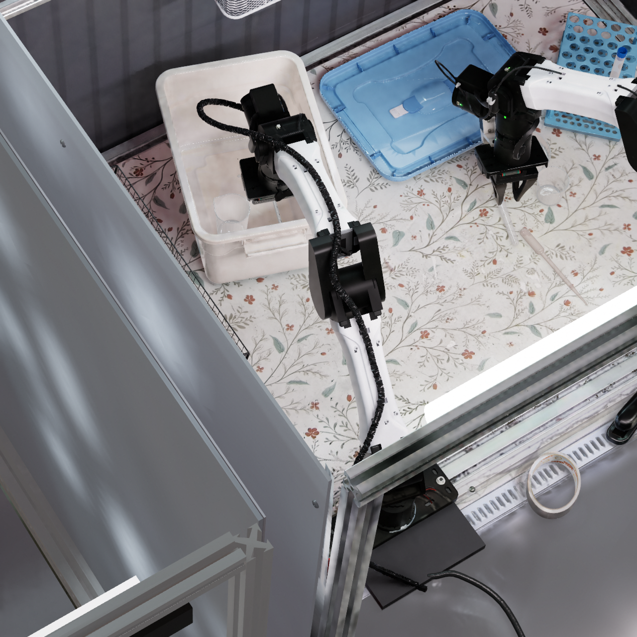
[request] Quick one: depth of the blue test tube rack at pixel 577,53? Use meters. A rough figure will do.
[reply] 3.1
[request] Estimate how far the clear round container at pixel 553,192 lies from the white mesh basket at pixel 266,5 in the physical scene. Use meters. A rough figure will do.
[reply] 0.6
[request] Need depth of the spot at 376,220 from the camera. Use meters. A rough figure will do.
[reply] 3.0
[request] distance from camera to the clear round container at pixel 553,192? Use meters. A rough figure will do.
[reply] 3.0
[request] Checking: how far is the white mesh basket at pixel 266,5 from my camera right now? Use meters. A rough figure will do.
[reply] 2.8
[request] Which one is closer to the lens, the spot at 518,626 or the spot at 354,75, in this image?
[reply] spot at 518,626
[request] How far do you reckon the blue test tube rack at pixel 577,53 is from the spot at 469,417? Use meters. A rough figure will do.
[reply] 1.5
[request] Depth to the spot at 580,304, please. Use meters. A rough figure will do.
[reply] 3.0
